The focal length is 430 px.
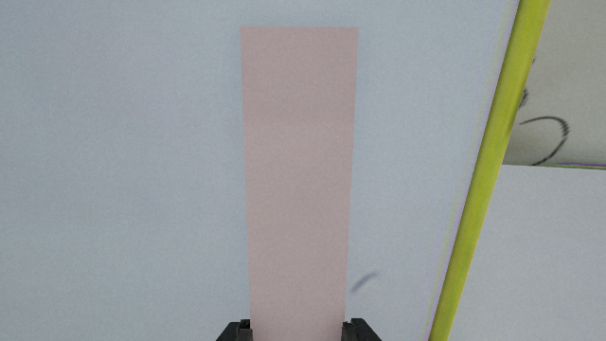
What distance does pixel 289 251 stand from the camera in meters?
0.09

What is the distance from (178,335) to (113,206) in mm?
58

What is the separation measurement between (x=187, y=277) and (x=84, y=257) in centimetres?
3.3

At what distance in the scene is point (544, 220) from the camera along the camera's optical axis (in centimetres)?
26.7

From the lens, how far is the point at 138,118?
116 mm

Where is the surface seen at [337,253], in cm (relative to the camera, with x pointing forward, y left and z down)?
(8.5, -0.7, 1.6)

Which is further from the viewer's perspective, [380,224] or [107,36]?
[380,224]

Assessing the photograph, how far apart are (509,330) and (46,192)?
8.84 inches

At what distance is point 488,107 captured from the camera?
11.5 centimetres

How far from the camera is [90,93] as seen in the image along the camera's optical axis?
11.2 cm

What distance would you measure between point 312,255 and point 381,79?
5.1cm

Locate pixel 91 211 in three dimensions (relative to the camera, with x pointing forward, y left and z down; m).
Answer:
(0.130, 0.063, 0.012)

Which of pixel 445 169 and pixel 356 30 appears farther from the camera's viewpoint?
pixel 445 169

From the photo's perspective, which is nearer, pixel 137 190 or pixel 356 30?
pixel 356 30

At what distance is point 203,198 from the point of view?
128 mm

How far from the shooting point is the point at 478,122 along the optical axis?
0.386ft

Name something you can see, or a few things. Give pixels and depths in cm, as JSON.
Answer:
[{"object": "pink sticky note", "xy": [291, 77], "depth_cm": 7.4}]

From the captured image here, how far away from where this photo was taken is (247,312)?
0.15 metres
